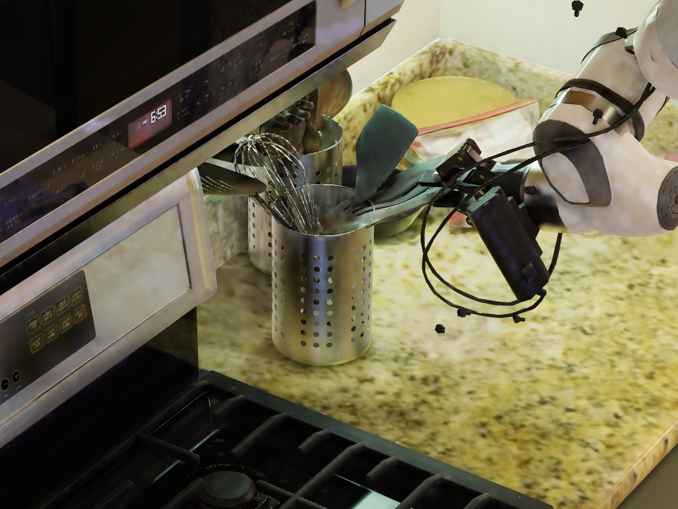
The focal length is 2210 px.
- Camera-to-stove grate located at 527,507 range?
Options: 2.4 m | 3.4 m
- 2.4 m
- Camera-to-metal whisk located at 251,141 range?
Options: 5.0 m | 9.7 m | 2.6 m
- 2.6 m
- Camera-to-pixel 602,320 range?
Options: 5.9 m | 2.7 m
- 2.7 m
